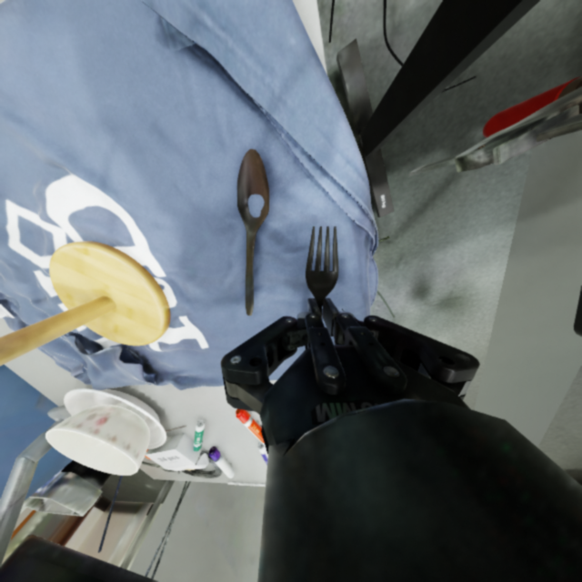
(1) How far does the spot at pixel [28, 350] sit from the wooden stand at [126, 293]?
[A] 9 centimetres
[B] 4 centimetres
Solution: A
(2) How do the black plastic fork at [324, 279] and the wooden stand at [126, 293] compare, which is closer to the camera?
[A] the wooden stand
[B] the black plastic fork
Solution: B
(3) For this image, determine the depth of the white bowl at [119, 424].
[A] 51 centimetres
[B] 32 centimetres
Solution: B
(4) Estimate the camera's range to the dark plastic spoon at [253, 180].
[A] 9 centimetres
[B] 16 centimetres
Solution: B
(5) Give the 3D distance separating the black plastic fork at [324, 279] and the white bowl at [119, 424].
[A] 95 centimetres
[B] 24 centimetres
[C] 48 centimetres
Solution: C
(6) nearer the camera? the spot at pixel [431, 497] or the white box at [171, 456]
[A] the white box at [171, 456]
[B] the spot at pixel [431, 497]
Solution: B
